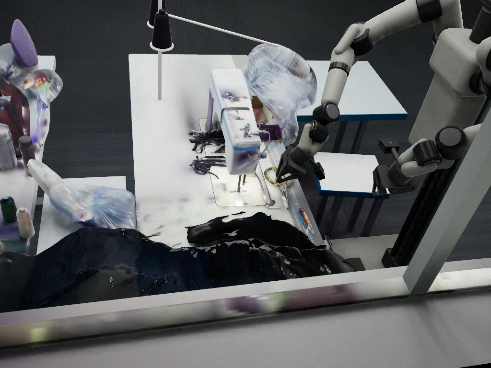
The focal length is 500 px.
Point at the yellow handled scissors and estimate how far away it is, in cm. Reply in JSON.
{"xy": [285, 200], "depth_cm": 157.7}
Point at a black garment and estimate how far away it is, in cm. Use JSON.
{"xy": [272, 235], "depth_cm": 145.1}
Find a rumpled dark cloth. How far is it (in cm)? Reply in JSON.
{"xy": [109, 262], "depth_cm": 116.9}
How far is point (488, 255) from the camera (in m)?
2.564
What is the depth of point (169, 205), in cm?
151.0
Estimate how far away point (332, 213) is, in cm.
222.1
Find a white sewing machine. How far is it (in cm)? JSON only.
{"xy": [236, 178], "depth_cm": 163.7}
